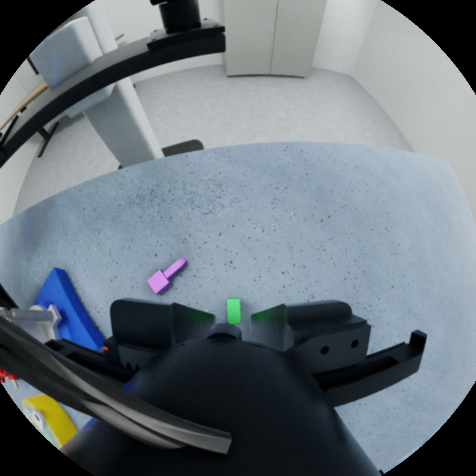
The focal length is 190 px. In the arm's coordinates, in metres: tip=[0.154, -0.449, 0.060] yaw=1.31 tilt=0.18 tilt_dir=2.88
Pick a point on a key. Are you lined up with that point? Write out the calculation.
Key: at (157, 283)
Spot straight below the gripper: (234, 315)
Offset right in the image ~ -0.076 m
Offset up in the image ~ 0.027 m
Image right, in the arm's axes = (cos(yaw), sin(yaw)) = (cos(1.31), sin(1.31)) = (0.258, 0.966)
Image up, in the arm's axes = (-sin(yaw), cos(yaw)) = (-0.966, 0.258)
Move = offset right * image right + offset up * image up = -0.076 * (0.258, 0.966) + 0.027 * (-0.966, 0.258) = (-0.046, -0.066) m
Target = tip + move = (0.154, -0.449) + (-0.046, -0.066) = (0.108, -0.515) m
Length of the move = sqrt((-0.046)**2 + (-0.066)**2) = 0.080 m
Lined up (within 0.02 m)? 0.080 >= 0.02, so no
